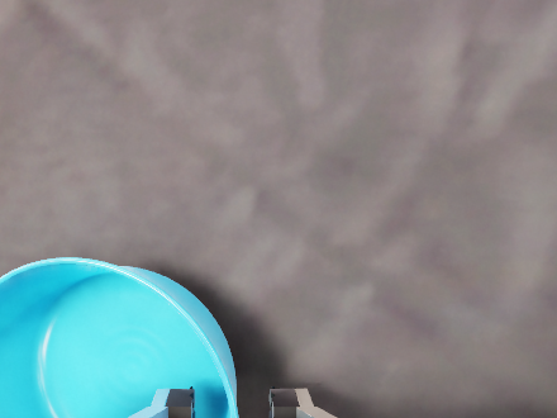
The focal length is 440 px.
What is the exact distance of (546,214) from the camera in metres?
0.175

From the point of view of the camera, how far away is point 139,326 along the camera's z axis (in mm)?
193

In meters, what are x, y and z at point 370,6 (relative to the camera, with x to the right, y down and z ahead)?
(0.036, -0.080, 0.179)

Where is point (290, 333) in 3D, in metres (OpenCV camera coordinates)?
(0.005, 0.053, 0.188)

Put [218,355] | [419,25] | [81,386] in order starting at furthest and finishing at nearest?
[81,386] → [419,25] → [218,355]

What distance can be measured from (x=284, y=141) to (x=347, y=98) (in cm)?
3.1

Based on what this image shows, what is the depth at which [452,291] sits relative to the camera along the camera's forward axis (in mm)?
180

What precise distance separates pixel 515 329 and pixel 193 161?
0.145 metres

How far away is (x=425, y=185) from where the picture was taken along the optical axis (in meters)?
0.179

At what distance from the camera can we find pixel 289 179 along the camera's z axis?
185 millimetres

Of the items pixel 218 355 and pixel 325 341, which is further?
pixel 325 341

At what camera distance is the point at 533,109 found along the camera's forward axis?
17.4 cm

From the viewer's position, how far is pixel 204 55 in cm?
18.7

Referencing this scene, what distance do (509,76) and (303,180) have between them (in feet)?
0.281

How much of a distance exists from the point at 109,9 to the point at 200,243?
11.4cm

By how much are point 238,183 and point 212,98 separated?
0.039 m

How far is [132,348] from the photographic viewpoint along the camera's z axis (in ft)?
0.636

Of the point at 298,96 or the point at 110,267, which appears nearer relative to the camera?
the point at 110,267

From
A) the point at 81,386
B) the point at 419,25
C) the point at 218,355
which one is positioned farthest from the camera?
the point at 81,386

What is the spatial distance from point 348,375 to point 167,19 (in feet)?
0.561

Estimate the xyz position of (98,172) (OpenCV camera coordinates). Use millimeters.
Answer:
(-84, -17, 196)

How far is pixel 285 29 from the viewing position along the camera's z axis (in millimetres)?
183
